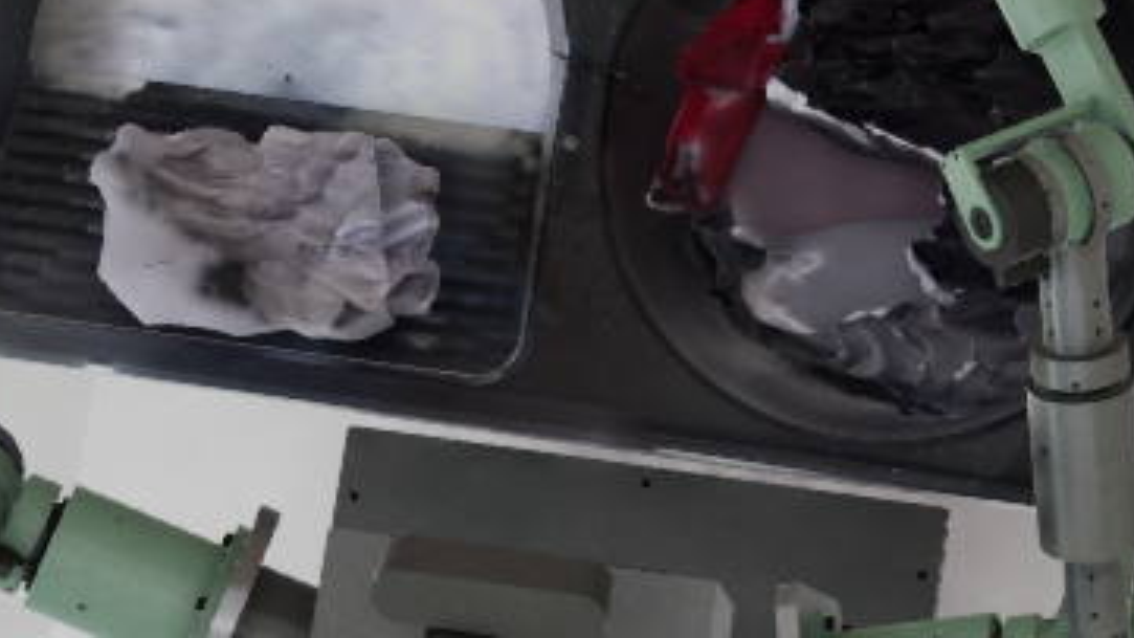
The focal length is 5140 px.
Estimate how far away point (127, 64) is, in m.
4.174
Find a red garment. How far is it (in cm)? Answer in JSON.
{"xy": [714, 121], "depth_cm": 412.8}
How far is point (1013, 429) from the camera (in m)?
4.020
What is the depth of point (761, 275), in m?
4.111
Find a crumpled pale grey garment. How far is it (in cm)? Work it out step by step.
Location: (306, 196)
Edges: (104, 228), (436, 235)
Apparent size = sqrt((436 - 104)^2 + (235 - 228)^2) = 332 px
Real size: about 26.1 cm
Distance from the camera = focal length * real size / apparent size = 5140 * 26.1 / 332 = 404.1 cm
